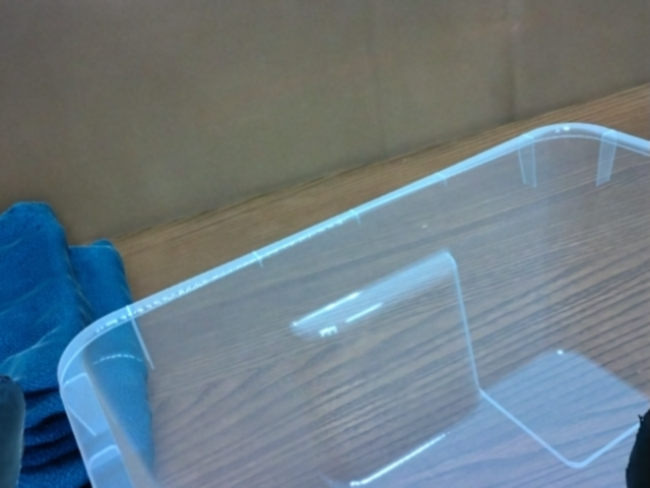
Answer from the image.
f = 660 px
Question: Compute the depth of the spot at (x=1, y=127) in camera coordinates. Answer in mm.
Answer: 552 mm.

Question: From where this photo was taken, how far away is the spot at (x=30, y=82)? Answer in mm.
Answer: 543 mm.

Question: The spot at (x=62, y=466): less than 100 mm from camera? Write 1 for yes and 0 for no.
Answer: 0

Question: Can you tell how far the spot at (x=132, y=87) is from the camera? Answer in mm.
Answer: 568 mm.

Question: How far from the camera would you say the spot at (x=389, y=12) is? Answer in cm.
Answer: 60.2 cm.

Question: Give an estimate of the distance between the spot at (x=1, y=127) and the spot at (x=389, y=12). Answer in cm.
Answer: 35.3 cm.

